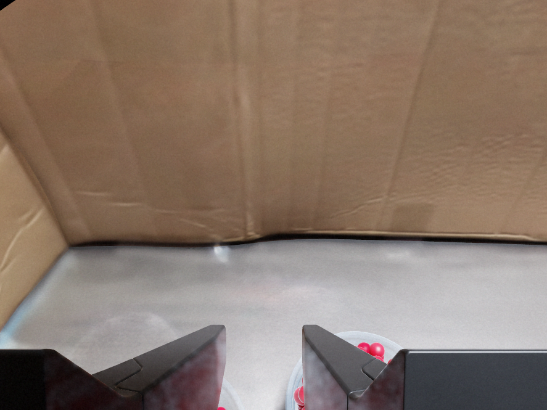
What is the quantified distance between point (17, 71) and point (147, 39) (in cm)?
10.9

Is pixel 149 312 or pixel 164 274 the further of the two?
pixel 164 274

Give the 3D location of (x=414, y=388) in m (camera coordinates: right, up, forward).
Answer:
(0.014, -0.018, 0.040)

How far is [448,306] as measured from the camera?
17.10 inches

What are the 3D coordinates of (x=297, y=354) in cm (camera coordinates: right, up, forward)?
(2.4, -14.5, 39.7)

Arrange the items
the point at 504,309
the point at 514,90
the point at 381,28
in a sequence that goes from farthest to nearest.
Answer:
the point at 504,309 → the point at 514,90 → the point at 381,28

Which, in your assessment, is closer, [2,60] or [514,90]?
[2,60]

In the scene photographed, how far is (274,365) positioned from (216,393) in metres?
0.311

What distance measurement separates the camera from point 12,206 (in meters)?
0.386

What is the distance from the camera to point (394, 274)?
18.19 inches

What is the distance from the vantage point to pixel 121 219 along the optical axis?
1.490 ft

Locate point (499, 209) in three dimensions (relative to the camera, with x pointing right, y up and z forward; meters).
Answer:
(0.255, -0.005, 0.454)

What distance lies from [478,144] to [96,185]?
383mm

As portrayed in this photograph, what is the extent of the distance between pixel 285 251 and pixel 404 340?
0.532 ft

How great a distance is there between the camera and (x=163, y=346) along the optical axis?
87 millimetres

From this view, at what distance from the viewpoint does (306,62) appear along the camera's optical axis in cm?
33.0

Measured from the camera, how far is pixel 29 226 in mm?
412

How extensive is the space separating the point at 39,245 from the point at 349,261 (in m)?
0.336

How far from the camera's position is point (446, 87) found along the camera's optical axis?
352mm

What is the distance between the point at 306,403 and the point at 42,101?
0.347 m

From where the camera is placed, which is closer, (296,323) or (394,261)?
(296,323)

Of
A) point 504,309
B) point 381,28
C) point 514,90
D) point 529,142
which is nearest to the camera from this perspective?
point 381,28

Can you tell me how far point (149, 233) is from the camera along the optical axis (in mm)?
468
